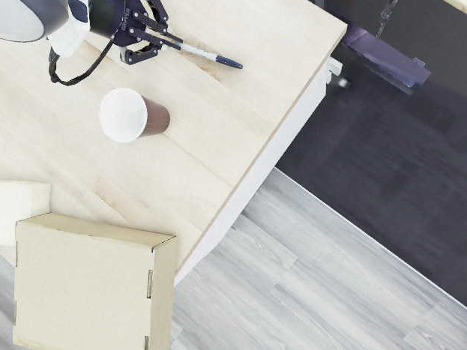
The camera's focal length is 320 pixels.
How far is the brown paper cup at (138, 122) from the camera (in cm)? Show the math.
Real size ≈ 11.4 cm
Endpoints: (101, 103), (160, 134)
Size in the image = √((160 − 101)² + (134 − 103)²) = 67 px
Depth = focal length × real size ÷ size in the image = 320 × 11.4 ÷ 67 = 54.4 cm
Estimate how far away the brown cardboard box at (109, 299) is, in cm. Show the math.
Real size ≈ 31.6 cm
Endpoints: (14, 281), (172, 311)
Size in the image = √((172 − 14)² + (311 − 281)²) = 161 px
Depth = focal length × real size ÷ size in the image = 320 × 31.6 ÷ 161 = 62.8 cm
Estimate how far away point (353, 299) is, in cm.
141.0
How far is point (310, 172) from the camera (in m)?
1.418
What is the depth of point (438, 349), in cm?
133.8
